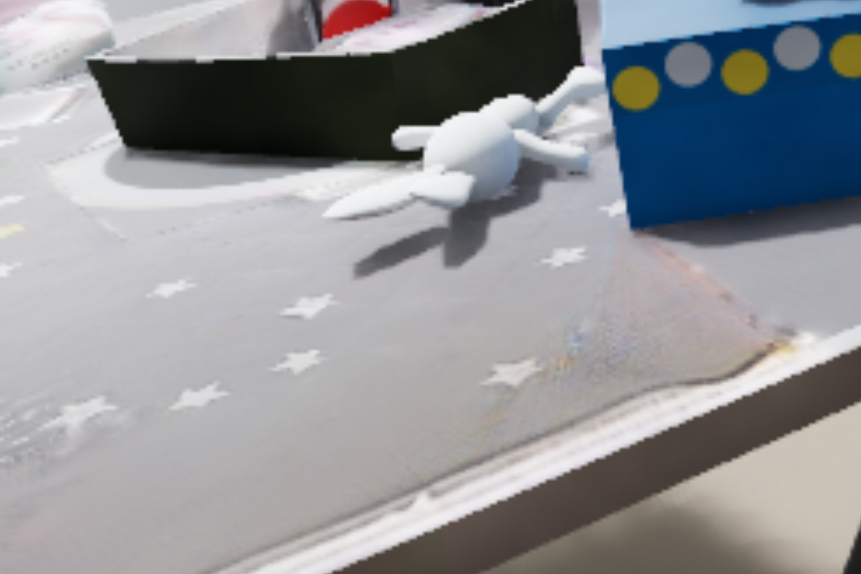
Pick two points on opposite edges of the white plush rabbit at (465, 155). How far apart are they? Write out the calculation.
Real span ≈ 4.7 cm
Endpoints: (453, 119), (481, 199)
Span in the image = sqrt((481 - 453)^2 + (199 - 119)^2) = 85 px
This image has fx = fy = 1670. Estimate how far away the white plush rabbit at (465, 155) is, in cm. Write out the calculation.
Distance = focal length * real span / span in the image = 1670 * 4.7 / 85 = 92.3 cm
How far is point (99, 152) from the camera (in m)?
1.17
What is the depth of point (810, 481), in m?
2.07
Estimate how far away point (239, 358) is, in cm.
75.2
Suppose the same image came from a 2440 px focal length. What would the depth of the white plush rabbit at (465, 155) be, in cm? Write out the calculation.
Distance = focal length * real span / span in the image = 2440 * 4.7 / 85 = 134.9 cm
